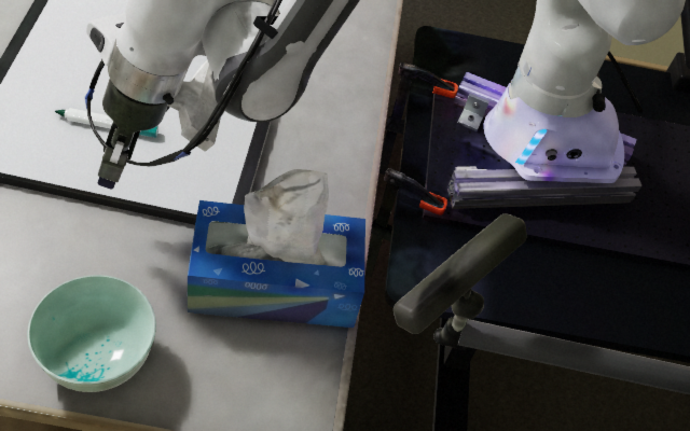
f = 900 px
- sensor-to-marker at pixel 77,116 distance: 1.340 metres
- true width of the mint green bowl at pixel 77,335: 0.152 metres
